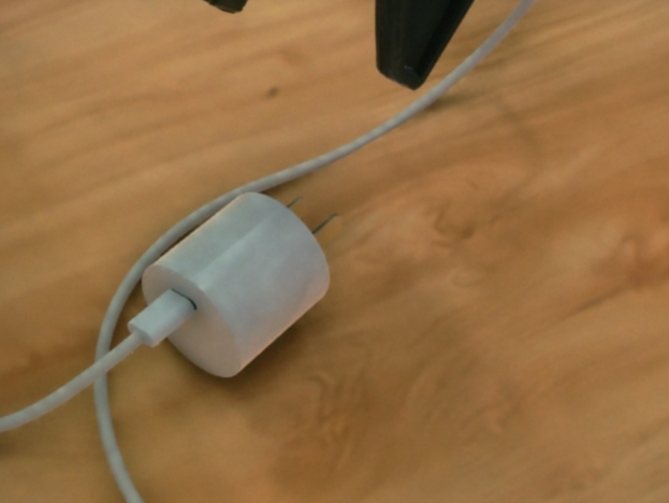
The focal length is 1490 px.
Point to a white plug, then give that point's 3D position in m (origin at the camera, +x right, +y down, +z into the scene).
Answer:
(273, 268), at (-0.015, 0.004, 0.372)

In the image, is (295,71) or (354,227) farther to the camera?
(295,71)

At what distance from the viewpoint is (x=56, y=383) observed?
0.383 metres

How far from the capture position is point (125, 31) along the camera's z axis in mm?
455

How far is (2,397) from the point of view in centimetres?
37.8

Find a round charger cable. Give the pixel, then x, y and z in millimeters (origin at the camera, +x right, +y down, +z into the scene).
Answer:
(112, 314), at (-58, 17, 392)

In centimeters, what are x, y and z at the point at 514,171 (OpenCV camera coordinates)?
(5.3, -2.4, 44.1)

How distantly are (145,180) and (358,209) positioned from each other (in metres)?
0.061

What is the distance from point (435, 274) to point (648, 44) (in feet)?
0.394

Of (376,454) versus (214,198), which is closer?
(376,454)

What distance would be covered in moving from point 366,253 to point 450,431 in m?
0.059

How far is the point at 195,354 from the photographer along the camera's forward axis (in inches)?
15.19

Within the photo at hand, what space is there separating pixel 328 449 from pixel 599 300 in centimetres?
9.2

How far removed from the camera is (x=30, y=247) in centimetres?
40.6

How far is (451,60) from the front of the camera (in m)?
0.464

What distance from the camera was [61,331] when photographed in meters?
0.392

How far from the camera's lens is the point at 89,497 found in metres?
0.365

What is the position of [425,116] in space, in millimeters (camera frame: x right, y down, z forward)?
(28, -41, 450)

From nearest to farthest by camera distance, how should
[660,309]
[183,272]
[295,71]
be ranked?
[183,272]
[660,309]
[295,71]
